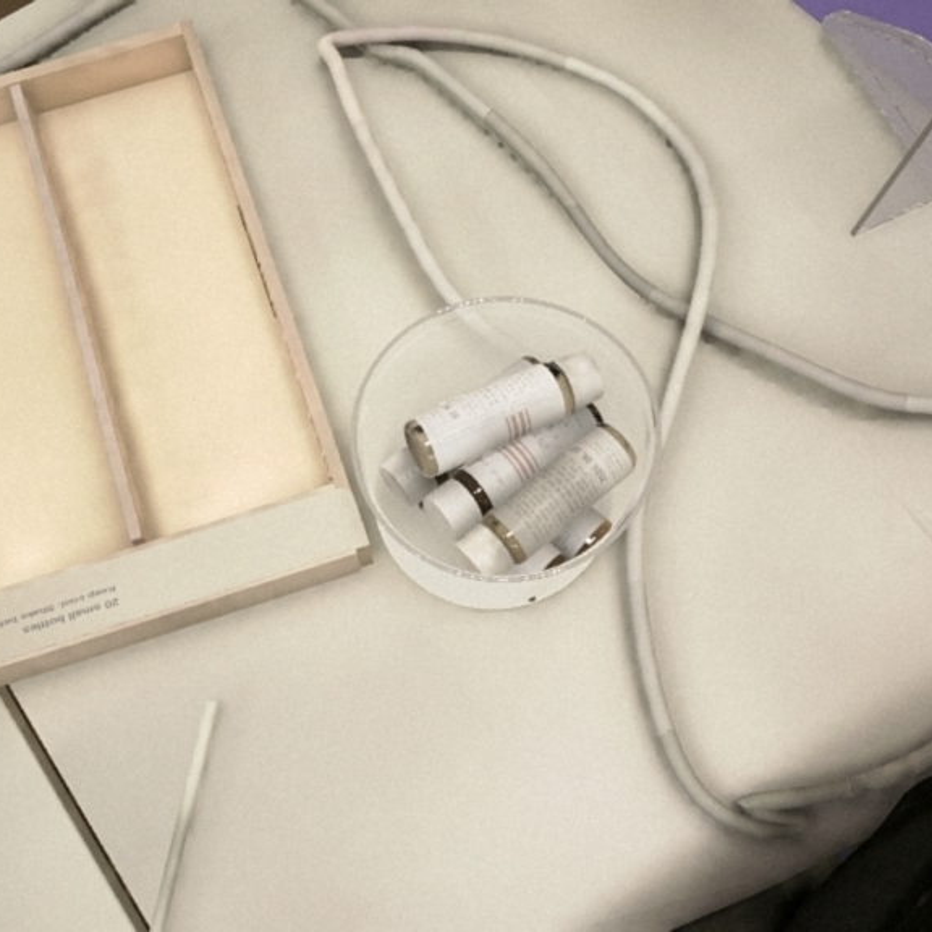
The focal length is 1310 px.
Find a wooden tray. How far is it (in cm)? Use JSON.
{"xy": [83, 502], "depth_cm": 56.7}
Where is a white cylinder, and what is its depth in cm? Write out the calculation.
Pixel: (518, 529)
Edges: (500, 541), (624, 438)
Span in the image = √((624 - 500)² + (541 - 438)²) = 161 px
Actual span ≈ 6.3 cm
Depth = focal length × actual span / span in the image = 1310 × 6.3 / 161 = 51.3 cm
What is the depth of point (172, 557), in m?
0.53
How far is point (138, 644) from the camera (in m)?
0.54
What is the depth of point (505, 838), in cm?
50.8
